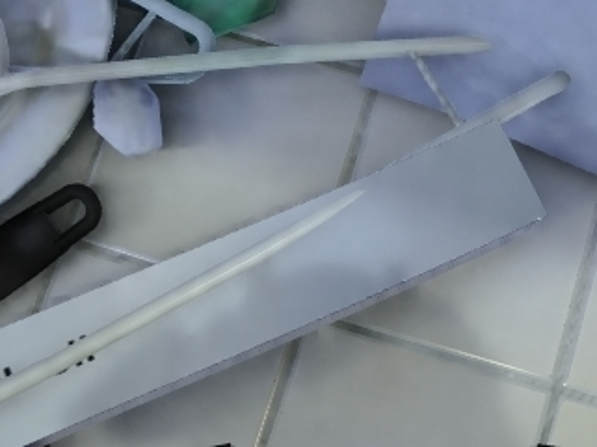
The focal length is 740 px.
Taking depth into account, the kitchen foil box at <423, 198> and the surface at <118, 237> are 143 millimeters apart.
As far as I can tell, the kitchen foil box at <423, 198> is 263 millimeters from the camera.
From the camera's viewpoint, the closer of the surface at <344, 280> and the surface at <248, 202> is the surface at <344, 280>.
